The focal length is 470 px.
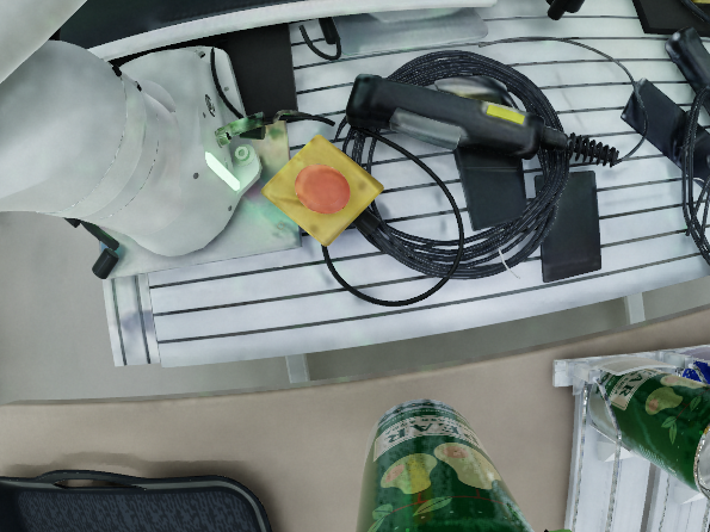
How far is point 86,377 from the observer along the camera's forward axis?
127.5 centimetres

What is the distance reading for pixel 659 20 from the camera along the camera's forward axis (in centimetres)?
42.0

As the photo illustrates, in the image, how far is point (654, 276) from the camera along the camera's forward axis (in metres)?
0.431

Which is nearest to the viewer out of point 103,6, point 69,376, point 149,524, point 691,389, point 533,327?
point 691,389

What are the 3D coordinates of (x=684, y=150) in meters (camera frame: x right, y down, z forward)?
(0.354, -0.122, 0.403)

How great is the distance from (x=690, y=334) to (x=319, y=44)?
1.474 feet

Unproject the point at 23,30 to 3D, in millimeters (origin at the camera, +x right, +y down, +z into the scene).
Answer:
(-125, -84, 126)

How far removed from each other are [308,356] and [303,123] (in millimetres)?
859

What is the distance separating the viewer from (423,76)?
43.8 cm

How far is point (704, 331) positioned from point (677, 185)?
0.221 metres

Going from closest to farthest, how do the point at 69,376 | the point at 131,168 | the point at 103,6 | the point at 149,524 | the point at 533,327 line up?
the point at 131,168
the point at 149,524
the point at 103,6
the point at 533,327
the point at 69,376

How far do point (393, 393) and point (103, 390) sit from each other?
1294 millimetres

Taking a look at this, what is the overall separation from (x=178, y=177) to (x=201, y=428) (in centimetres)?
19.2

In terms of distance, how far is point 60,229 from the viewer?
1.295 m

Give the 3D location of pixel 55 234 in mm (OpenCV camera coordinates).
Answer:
(-973, -93, 1296)

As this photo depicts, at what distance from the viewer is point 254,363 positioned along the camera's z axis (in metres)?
1.234

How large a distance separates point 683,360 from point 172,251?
1.458ft

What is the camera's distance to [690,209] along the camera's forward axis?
0.411 m

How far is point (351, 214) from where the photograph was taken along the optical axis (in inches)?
15.43

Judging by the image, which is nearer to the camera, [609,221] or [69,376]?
[609,221]

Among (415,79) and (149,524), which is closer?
(149,524)

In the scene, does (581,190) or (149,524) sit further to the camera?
(581,190)

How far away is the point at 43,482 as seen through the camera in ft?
0.965
